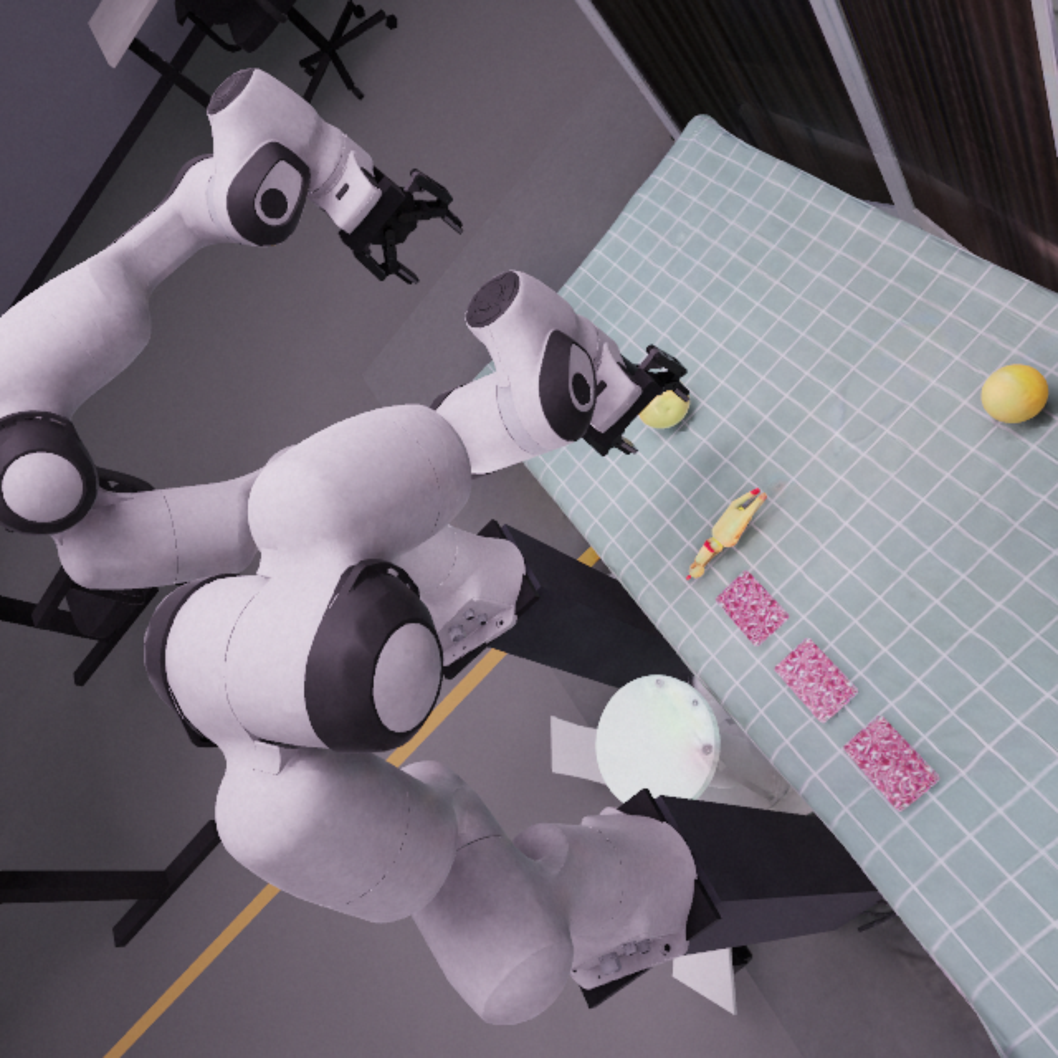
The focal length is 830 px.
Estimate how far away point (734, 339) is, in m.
1.18
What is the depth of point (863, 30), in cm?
118.4
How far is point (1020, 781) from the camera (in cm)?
81.3
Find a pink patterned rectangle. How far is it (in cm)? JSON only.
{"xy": [815, 695], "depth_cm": 95.3}
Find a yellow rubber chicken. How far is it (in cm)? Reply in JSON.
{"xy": [728, 529], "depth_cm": 106.2}
